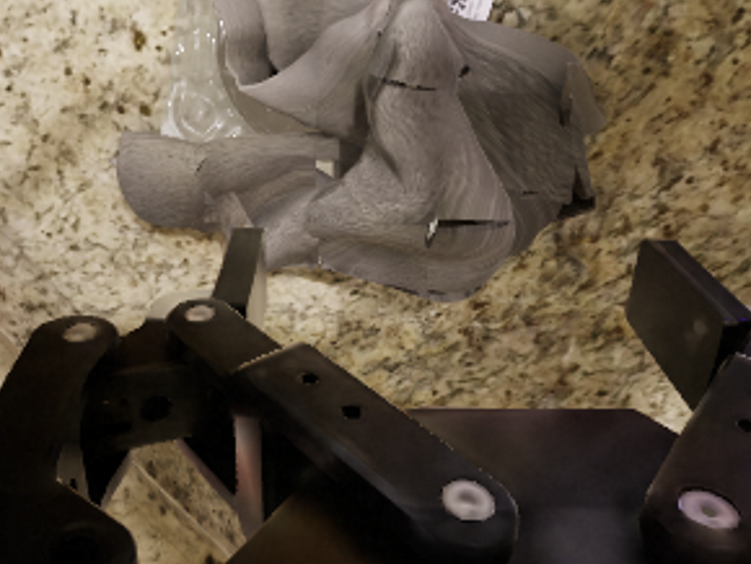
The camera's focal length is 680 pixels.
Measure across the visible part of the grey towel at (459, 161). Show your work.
Physical size ≈ 21.3 cm
Edge pixels: (230, 72), (590, 213)
Size in the image = √((590 − 230)² + (213 − 72)²) = 387 px
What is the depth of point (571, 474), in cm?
8.5
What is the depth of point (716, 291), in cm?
13.1
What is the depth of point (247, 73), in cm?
37.5
